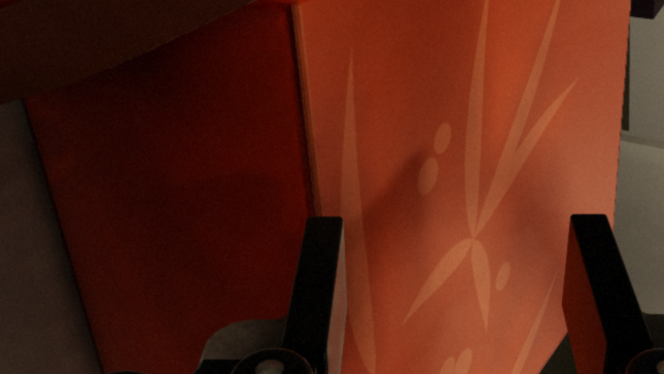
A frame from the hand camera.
**Depth to the point at 267,249, please.
1. 21.0 centimeters 2. 13.7 centimeters**
1

**Depth to the point at 553,210, please.
1. 31.8 centimeters 2. 46.2 centimeters**
1

**Depth to the point at 127,338, please.
1. 9.3 centimeters 2. 15.9 centimeters 3. 27.2 centimeters 4. 46.5 centimeters**
3

**Depth to the point at 71,318, please.
1. 50.3 centimeters 2. 27.9 centimeters**
2

**Depth to the point at 312,10, please.
1. 4.3 centimeters 2. 6.8 centimeters 3. 10.8 centimeters 4. 17.3 centimeters**
4

**Depth to the point at 161,199, please.
1. 10.2 centimeters 2. 6.8 centimeters 3. 15.2 centimeters 4. 22.7 centimeters**
4

